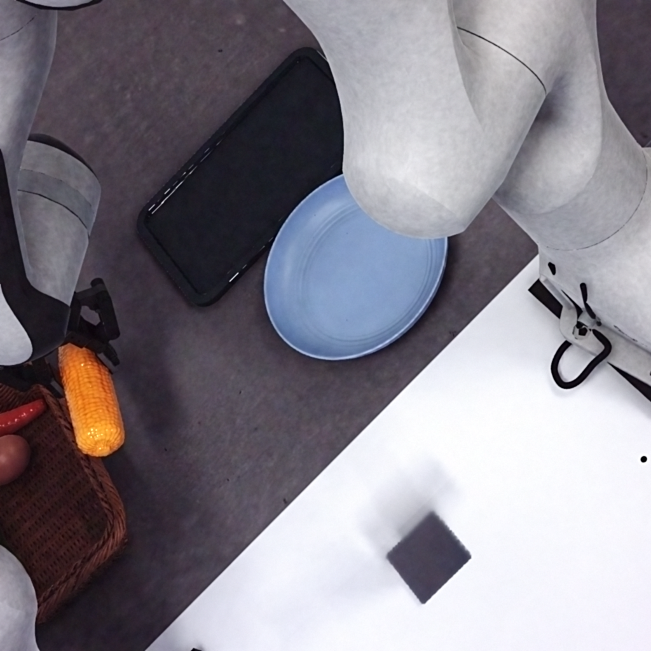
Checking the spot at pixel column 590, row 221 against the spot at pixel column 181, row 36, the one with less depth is the spot at pixel column 590, row 221.
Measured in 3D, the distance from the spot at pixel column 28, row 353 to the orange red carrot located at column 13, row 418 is 0.5 m.
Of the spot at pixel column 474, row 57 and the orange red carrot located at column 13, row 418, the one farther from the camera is the orange red carrot located at column 13, row 418.
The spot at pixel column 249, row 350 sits 1.6 m from the camera.
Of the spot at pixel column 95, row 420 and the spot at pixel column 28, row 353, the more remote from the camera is the spot at pixel column 95, row 420.
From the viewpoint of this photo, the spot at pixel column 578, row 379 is 1.3 m away.
